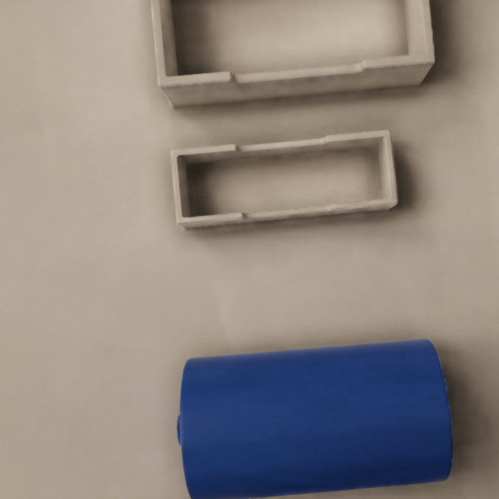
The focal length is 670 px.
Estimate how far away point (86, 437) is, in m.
0.173
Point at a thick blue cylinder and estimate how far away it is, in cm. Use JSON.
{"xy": [228, 422], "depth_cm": 14.1}
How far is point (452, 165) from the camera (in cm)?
17.7
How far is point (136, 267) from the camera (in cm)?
17.4
